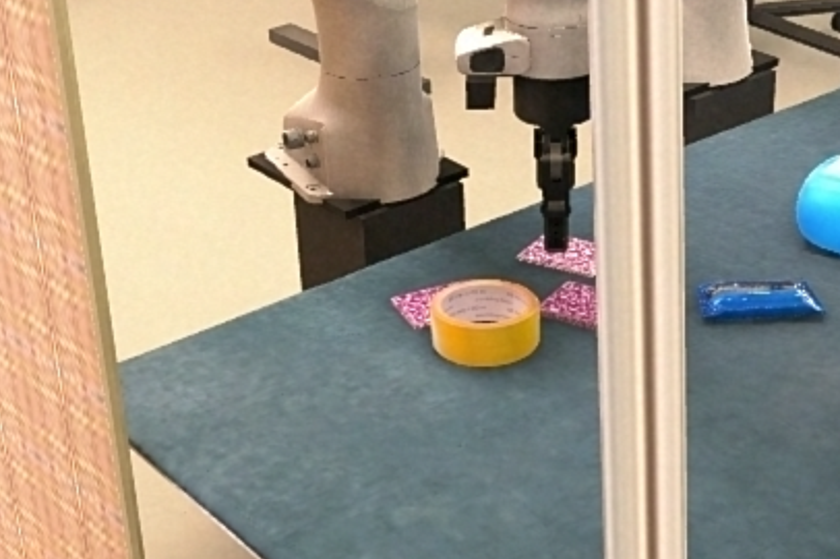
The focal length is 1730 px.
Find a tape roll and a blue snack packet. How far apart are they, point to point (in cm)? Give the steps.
Tape roll: pixel (458, 311), depth ≈ 163.9 cm
Blue snack packet: pixel (716, 301), depth ≈ 162.0 cm
Gap in the image plane ≈ 24.1 cm
Depth gap = 163.9 − 162.0 = 1.9 cm
Distance = √(gap in the image plane² + depth gap²) = √(24.1² + 1.9²) = 24.2 cm
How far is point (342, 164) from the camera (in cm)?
189.4
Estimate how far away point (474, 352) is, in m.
1.569
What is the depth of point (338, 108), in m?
1.882
